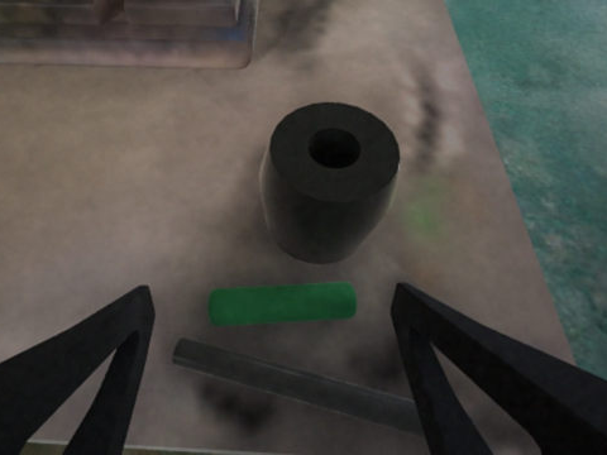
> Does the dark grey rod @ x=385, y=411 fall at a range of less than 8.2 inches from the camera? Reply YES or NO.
YES.
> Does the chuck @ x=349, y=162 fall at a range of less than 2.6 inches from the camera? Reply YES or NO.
NO.
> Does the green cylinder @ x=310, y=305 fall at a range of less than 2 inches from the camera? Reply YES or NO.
NO.
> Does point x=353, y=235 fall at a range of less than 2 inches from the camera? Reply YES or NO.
NO.
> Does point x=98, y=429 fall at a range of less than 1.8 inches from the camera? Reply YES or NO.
NO.
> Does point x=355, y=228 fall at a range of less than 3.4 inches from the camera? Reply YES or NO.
NO.
